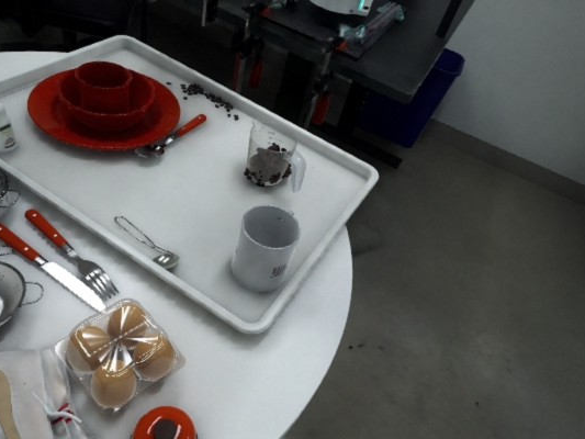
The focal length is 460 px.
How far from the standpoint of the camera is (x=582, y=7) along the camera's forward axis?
6.325ft

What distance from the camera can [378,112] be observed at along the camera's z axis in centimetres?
229.4

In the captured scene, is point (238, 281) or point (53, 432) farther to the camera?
point (238, 281)

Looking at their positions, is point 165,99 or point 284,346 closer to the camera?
point 284,346

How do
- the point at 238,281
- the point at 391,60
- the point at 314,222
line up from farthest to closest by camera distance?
the point at 391,60, the point at 314,222, the point at 238,281

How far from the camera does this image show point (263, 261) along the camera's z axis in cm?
60.1

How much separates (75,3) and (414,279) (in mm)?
1615

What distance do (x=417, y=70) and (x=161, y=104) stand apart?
1.983ft

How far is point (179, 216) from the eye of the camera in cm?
71.2

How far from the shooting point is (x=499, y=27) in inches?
82.37

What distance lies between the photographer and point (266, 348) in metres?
0.598

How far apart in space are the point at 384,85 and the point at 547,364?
4.021 feet

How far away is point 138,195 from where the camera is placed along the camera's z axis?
2.368 ft

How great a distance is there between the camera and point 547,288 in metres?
1.898

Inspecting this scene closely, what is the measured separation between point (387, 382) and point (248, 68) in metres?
1.857

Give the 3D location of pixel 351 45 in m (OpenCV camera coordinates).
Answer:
(0.139, -0.409, 1.079)

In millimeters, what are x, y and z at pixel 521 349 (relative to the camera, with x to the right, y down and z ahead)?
(815, 462, 1642)
